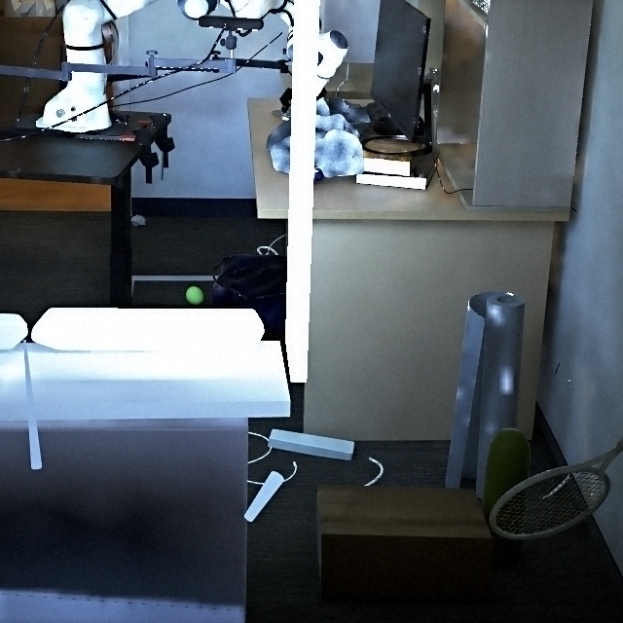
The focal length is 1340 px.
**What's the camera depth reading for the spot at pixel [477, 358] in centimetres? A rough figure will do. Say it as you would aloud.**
three hundred thirty-six centimetres

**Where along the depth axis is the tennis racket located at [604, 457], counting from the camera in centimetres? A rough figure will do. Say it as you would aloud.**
two hundred ninety-five centimetres

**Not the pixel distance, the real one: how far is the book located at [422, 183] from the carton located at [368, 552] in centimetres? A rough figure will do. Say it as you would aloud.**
one hundred eleven centimetres

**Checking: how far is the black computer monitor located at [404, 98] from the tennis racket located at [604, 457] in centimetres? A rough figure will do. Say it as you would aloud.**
one hundred eighteen centimetres

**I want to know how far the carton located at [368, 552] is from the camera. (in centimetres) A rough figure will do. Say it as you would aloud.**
three hundred eight centimetres

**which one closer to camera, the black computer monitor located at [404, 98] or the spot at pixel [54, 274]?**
the black computer monitor located at [404, 98]

